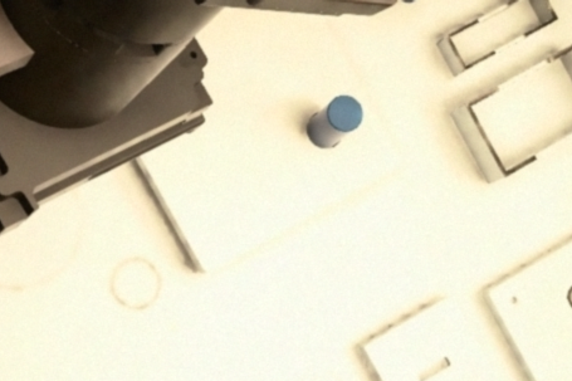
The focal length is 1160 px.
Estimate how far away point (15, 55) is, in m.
0.303
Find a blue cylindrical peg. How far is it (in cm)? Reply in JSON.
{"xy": [347, 120], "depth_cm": 49.4}
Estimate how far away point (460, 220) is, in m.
0.554
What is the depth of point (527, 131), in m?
0.562
